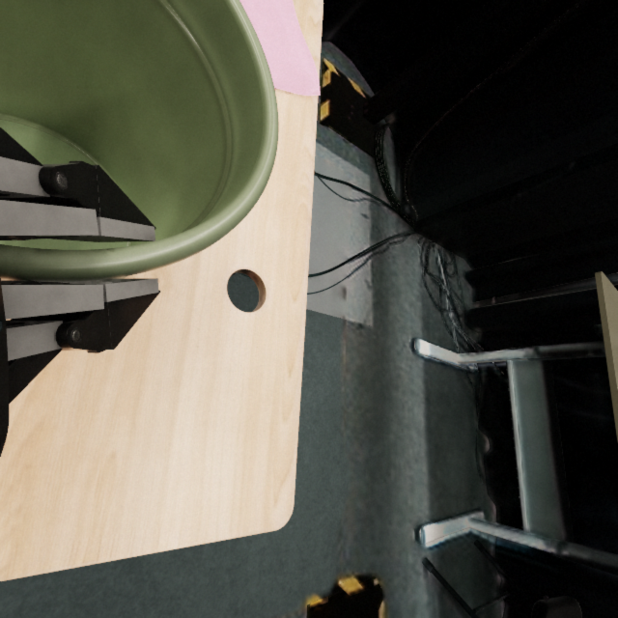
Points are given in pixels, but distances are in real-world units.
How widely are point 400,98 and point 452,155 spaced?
0.348m

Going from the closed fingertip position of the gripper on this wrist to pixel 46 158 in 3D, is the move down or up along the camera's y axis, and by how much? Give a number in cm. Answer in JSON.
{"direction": "up", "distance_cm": 10.2}

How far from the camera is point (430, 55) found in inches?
56.94

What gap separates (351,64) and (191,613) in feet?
7.048

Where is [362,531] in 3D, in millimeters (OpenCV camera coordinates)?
(187, 775, 1261)

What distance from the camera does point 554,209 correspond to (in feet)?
4.957

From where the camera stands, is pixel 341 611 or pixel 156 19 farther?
pixel 341 611

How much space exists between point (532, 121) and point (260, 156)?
4.999 ft

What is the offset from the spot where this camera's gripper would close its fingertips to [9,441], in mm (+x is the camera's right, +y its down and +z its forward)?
(-136, 116, 105)

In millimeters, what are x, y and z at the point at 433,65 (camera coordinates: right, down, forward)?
(492, -967, 1436)

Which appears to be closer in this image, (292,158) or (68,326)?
(68,326)

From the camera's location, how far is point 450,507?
160.4 cm

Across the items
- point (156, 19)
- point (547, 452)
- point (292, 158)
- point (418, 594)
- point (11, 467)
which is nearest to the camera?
point (156, 19)

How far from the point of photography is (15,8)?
0.714 feet

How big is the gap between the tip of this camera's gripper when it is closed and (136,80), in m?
0.172

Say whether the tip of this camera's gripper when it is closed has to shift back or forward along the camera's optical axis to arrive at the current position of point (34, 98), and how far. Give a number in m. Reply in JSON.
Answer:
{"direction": "forward", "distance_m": 0.120}

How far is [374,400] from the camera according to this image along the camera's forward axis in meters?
1.417

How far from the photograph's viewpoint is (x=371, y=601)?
1221mm

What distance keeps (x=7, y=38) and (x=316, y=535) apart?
1286mm

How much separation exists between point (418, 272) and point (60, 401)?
5.534 feet

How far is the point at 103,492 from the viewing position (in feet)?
0.950

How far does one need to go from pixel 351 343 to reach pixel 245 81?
1.231 m

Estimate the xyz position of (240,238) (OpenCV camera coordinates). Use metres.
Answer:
(-0.078, -0.081, 0.415)

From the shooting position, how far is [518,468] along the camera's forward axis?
153.4cm

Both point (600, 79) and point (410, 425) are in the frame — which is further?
point (410, 425)

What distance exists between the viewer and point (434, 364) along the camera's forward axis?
1723 millimetres

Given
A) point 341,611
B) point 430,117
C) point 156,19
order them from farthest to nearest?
1. point 430,117
2. point 341,611
3. point 156,19
